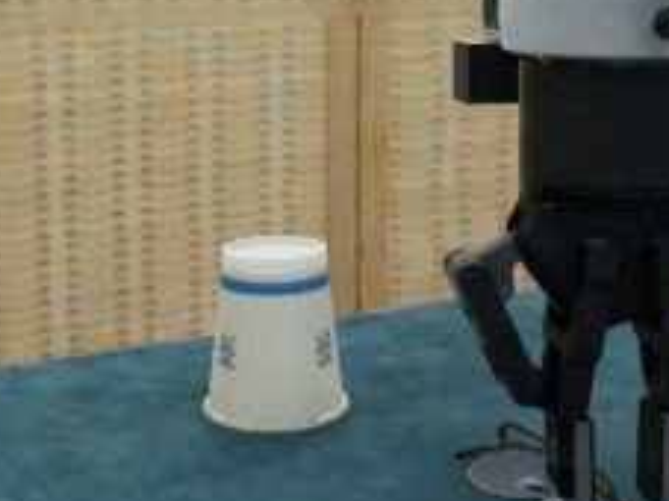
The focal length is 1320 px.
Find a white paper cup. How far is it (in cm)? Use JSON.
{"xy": [281, 346], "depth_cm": 63.5}
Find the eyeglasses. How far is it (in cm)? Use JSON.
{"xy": [511, 464], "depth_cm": 58.7}
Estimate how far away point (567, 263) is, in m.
0.48
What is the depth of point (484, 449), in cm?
58.6
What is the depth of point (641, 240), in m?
0.49
